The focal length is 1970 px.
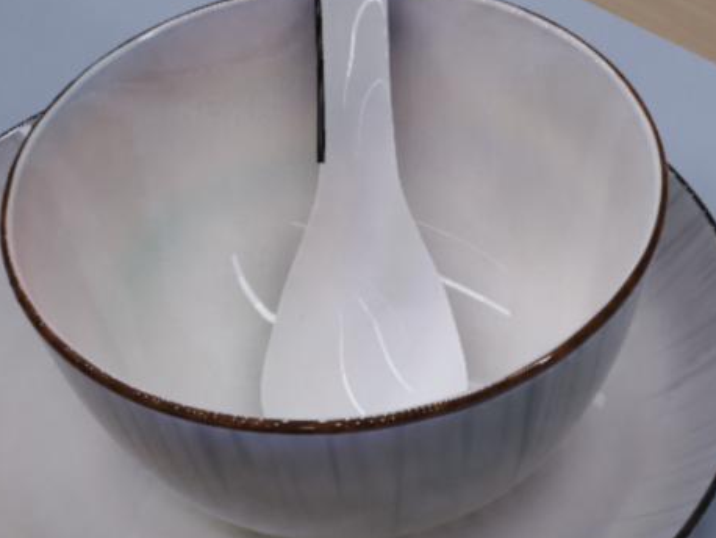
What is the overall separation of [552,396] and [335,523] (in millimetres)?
44

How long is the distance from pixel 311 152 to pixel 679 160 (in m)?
0.10

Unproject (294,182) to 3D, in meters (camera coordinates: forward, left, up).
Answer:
(0.405, 0.013, 0.018)

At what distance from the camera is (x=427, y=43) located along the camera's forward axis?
39.0 centimetres

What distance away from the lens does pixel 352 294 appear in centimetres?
38.8

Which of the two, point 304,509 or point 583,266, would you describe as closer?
point 304,509

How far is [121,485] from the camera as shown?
1.270 ft

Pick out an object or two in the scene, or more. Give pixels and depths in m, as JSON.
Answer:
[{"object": "white ceramic spoon", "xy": [319, 360], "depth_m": 0.383}]

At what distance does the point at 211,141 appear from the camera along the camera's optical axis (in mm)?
396

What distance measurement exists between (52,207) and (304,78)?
6.2 centimetres

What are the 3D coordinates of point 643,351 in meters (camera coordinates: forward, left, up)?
(0.391, -0.057, -0.016)

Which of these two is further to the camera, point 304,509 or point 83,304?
point 83,304

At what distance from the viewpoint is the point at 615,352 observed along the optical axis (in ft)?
1.10

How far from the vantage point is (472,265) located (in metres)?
0.40

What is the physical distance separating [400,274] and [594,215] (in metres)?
0.04

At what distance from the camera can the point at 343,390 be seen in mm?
382

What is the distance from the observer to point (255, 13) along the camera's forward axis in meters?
0.39

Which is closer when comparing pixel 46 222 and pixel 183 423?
pixel 183 423
